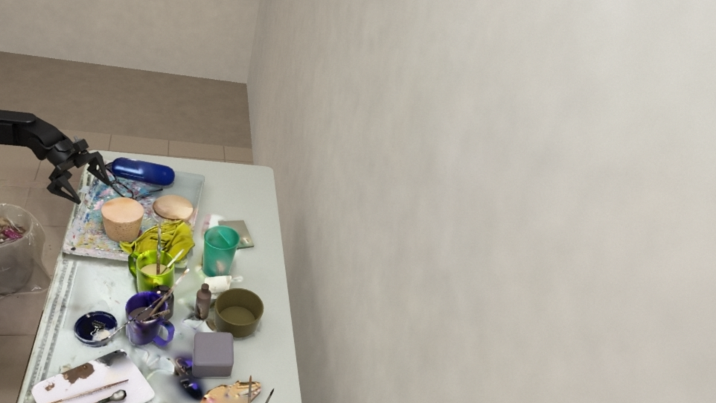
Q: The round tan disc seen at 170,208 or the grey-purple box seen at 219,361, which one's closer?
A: The grey-purple box
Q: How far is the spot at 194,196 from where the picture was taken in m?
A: 1.70 m
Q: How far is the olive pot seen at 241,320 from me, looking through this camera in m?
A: 1.40 m
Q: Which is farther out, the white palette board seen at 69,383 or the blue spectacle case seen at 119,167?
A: The blue spectacle case
